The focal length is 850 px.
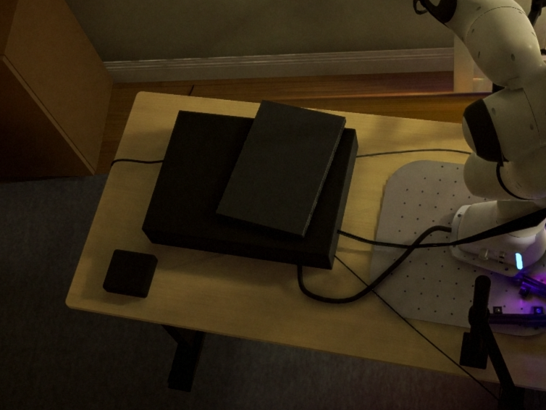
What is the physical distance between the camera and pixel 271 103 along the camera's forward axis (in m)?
2.208

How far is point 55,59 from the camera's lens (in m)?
2.998

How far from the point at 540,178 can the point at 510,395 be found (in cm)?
46.2

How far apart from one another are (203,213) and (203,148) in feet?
0.612

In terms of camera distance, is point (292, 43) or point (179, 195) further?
point (292, 43)

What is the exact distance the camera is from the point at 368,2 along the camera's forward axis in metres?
2.988

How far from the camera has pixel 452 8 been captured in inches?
58.02

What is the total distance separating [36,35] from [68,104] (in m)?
0.317

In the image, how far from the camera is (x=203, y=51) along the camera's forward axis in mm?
3336

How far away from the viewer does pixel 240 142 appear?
86.56 inches

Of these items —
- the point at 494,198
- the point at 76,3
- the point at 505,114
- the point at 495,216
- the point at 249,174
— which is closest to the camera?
the point at 505,114

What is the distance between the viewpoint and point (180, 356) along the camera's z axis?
9.420ft

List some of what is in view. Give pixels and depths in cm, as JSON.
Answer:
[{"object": "laptop", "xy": [284, 175], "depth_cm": 210.6}]

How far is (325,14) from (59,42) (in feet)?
3.130

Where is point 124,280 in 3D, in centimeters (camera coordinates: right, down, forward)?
(-37.3, 18.9, 213.9)

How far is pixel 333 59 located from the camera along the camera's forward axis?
328.9 cm

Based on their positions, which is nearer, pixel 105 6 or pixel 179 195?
pixel 179 195

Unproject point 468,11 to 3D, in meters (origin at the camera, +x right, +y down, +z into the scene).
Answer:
(0.333, -0.329, 1.456)
